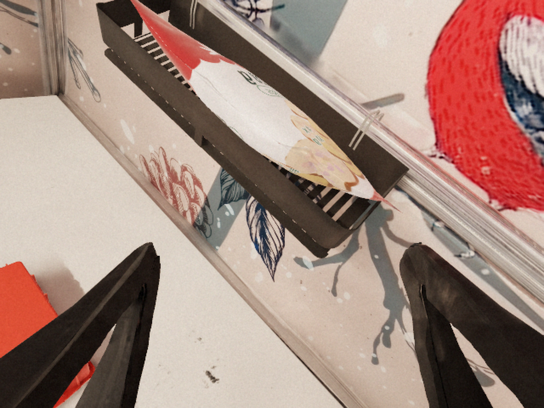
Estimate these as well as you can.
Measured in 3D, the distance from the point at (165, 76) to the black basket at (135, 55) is 5.5 centimeters.
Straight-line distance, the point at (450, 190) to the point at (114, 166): 67.0 centimeters.
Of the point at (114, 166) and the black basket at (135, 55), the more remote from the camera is the point at (114, 166).
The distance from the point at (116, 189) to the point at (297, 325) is 48.9 centimeters.
